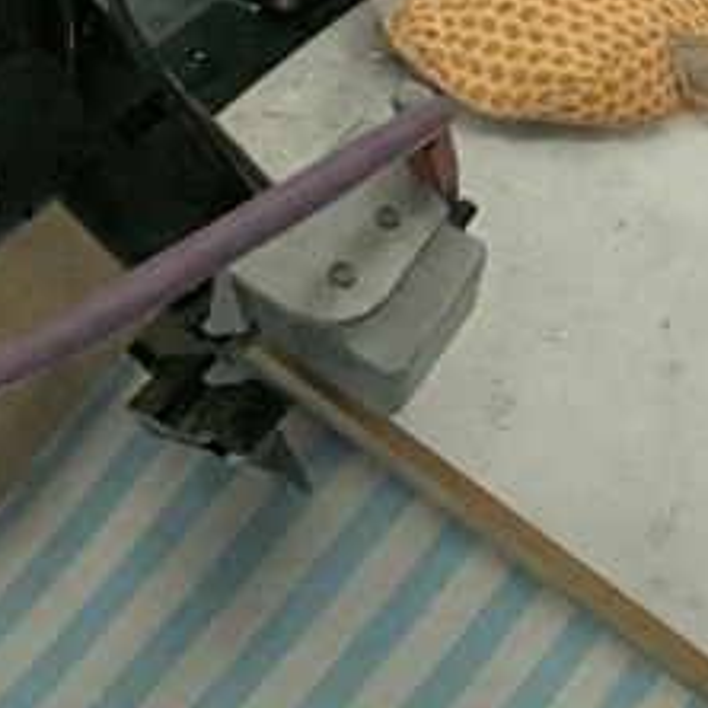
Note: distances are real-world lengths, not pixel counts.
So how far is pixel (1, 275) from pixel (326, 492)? 7.6 inches
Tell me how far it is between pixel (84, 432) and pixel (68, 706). 5.9 inches
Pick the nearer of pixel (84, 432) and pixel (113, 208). Pixel (113, 208)
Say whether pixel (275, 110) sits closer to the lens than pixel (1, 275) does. No
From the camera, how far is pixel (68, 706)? 11.2 inches
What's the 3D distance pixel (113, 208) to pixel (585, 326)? 14.7 inches
